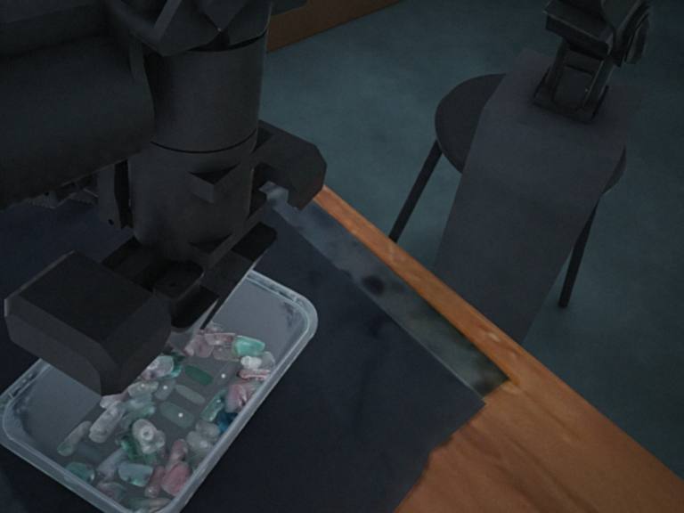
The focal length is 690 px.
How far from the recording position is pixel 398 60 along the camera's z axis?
207.9 cm

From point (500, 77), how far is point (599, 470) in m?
0.932

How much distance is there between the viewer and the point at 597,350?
1.436 metres

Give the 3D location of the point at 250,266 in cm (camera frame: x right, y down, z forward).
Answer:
(-4.9, 0.5, 36.9)

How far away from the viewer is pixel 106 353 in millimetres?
277

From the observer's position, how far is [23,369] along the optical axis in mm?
444

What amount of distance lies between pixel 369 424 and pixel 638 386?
1.116 m

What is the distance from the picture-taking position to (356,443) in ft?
1.428

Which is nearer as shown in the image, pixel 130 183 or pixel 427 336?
pixel 130 183

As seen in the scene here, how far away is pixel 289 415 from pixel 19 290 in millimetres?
202

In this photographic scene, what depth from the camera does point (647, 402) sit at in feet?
4.477

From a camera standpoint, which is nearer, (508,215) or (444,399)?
(444,399)

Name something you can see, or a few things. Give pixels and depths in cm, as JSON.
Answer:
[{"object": "green press-on nail", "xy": [197, 374], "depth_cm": 44.6}]

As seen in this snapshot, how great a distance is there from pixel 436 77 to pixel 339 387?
5.633 feet

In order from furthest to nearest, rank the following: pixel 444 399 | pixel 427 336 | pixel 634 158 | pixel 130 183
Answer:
pixel 634 158 → pixel 427 336 → pixel 444 399 → pixel 130 183

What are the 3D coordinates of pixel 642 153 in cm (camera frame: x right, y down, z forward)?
(82.8, -28.3, 190.2)

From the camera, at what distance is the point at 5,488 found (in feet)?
1.290

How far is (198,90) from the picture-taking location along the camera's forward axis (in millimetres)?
263
